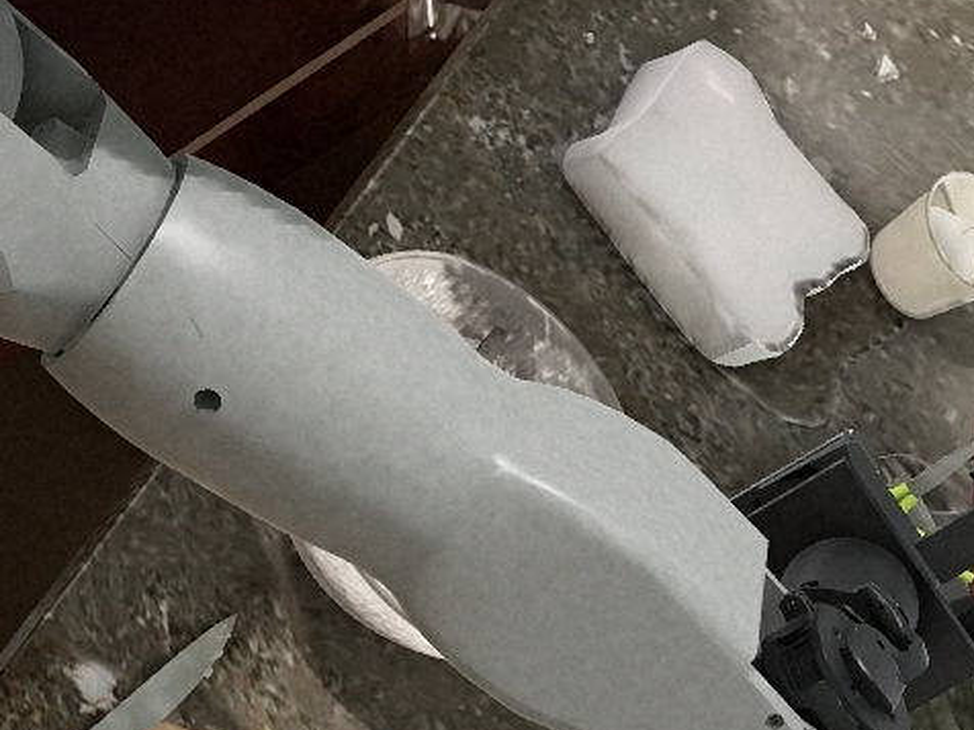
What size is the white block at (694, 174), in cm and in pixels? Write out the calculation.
Actual size ≈ 12.8 cm
Edge pixels: (628, 87), (802, 317)
Size in pixels = √((802 - 628)² + (317 - 87)²) = 288 px
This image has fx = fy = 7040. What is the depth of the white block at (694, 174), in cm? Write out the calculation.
Distance from the camera = focal length · actual size / size in pixels = 7040 · 12.8 / 288 = 312.9 cm
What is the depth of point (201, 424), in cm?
257.4
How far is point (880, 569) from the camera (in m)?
2.774
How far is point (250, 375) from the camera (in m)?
2.566
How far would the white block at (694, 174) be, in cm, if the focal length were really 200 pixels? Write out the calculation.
Distance from the camera = focal length · actual size / size in pixels = 200 · 12.8 / 288 = 8.9 cm
